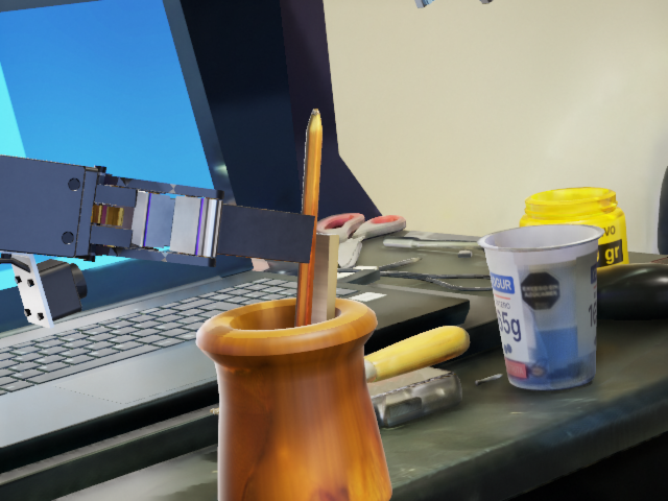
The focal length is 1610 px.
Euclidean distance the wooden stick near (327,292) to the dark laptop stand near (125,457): 16.8 cm
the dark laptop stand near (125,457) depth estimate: 88.2 cm
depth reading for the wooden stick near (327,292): 79.7 cm
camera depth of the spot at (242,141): 159.0 cm
